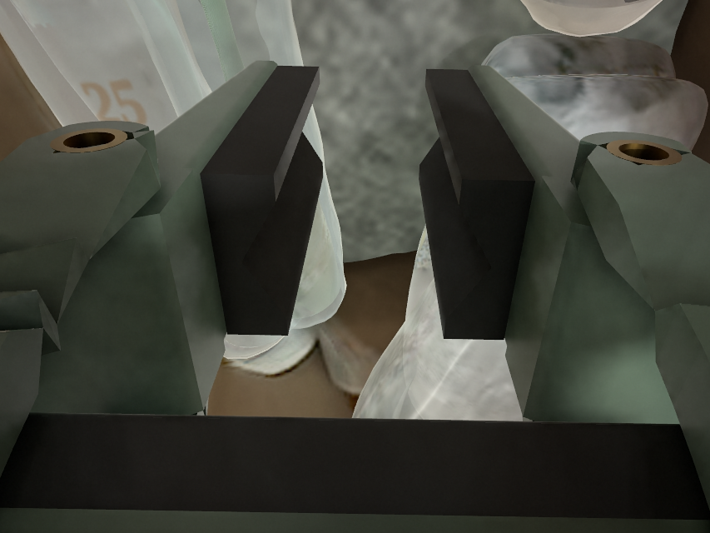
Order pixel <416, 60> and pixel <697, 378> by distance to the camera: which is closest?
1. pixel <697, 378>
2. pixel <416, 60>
1.
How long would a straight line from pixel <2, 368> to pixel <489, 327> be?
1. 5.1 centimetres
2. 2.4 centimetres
1.
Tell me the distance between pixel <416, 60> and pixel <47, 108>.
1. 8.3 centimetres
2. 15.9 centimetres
2.
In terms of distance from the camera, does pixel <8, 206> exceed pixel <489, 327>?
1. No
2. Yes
1.
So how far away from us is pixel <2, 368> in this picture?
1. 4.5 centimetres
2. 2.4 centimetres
2.
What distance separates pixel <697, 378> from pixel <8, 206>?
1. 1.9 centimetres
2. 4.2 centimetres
2.
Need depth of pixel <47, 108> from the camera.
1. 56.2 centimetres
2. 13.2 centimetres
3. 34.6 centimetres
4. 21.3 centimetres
4.
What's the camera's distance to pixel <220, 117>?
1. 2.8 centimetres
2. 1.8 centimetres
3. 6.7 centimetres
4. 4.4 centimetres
3.
